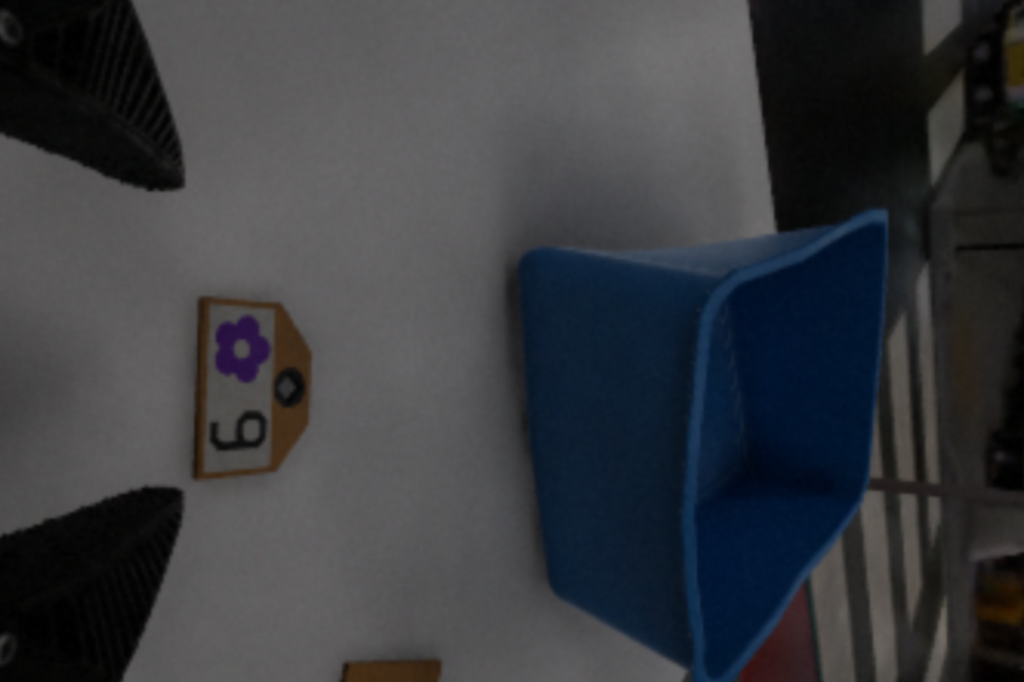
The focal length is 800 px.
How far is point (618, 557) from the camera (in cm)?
34.0
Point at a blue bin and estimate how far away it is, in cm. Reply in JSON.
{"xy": [720, 464], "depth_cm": 55.6}
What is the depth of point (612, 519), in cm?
33.5
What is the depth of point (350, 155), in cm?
28.5
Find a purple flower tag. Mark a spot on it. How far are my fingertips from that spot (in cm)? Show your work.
Where the fingertips would meet: at (185, 339), depth ≈ 20.1 cm
Purple flower tag: at (266, 421), depth ≈ 25.5 cm
Forward = object depth - fingertip depth = 25.5 - 20.1 = 5.4 cm
Right of the fingertips ≈ 0.7 cm
Down from the fingertips ≈ 2.5 cm
Straight-line distance = √(forward² + right² + down²) = √(5.4² + 0.7² + 2.5²) = 6.0 cm
